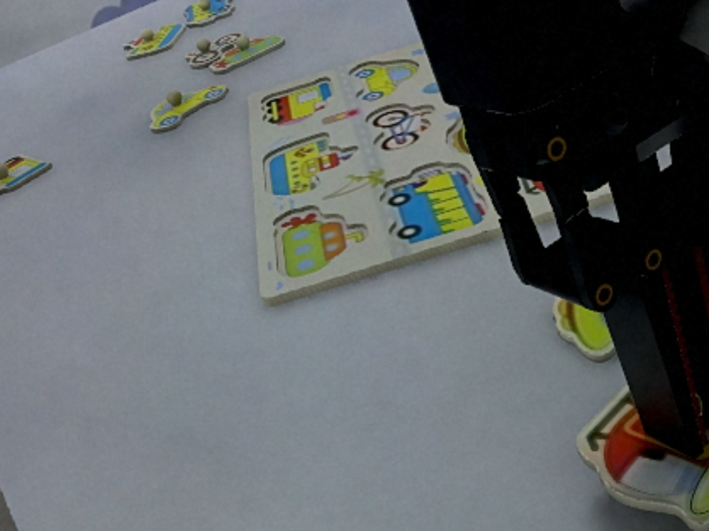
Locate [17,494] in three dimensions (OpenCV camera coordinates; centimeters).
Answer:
(-15.3, 10.4, 42.1)

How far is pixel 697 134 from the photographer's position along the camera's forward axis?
24.9 centimetres

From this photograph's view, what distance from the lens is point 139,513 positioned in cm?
38.9

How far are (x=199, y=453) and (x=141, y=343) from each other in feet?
0.346

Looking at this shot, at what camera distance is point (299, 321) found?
1.542ft

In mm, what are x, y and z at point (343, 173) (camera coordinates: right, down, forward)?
(-7, -59, 577)

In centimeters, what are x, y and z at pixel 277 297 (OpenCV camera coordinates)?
(-4.1, 1.7, 48.4)

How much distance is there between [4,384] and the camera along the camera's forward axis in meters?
0.499

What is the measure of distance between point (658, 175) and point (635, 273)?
44 mm

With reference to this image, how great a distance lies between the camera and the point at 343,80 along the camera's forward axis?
70.5 cm

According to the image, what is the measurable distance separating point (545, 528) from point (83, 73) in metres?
0.747

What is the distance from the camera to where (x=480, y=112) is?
0.236 m

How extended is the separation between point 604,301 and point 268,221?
0.332m

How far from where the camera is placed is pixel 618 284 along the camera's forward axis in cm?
25.2

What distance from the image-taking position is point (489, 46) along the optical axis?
209 millimetres

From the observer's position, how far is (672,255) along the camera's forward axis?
27.6cm

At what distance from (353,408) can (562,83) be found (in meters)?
0.224
